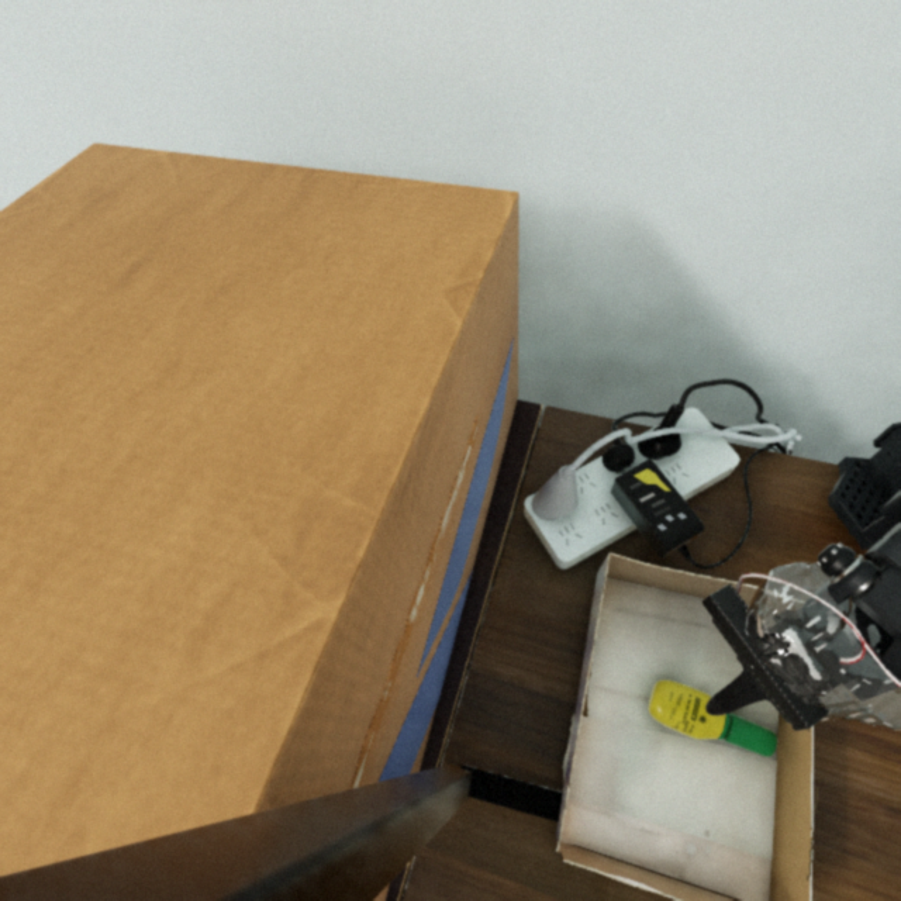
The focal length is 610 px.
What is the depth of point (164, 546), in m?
0.261
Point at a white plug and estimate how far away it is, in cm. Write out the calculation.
Location: (555, 494)
Opposite edges: (545, 482), (573, 510)
Apparent span = sqrt((573 - 545)**2 + (510 - 482)**2) = 40 px
Real span ~ 3.7 cm
Distance = focal length * real span / apparent span = 610 * 3.7 / 40 = 56.4 cm
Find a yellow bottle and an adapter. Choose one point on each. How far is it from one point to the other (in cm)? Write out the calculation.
Yellow bottle: pixel (672, 698), depth ~ 50.5 cm
Adapter: pixel (668, 511), depth ~ 54.9 cm
Difference in the image plane ~ 15.1 cm
Depth difference = 54.9 - 50.5 = 4.4 cm
Distance = sqrt(difference in the image plane**2 + depth difference**2) = sqrt(15.1**2 + 4.4**2) = 15.7 cm
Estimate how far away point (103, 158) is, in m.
0.487
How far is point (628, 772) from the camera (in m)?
0.507
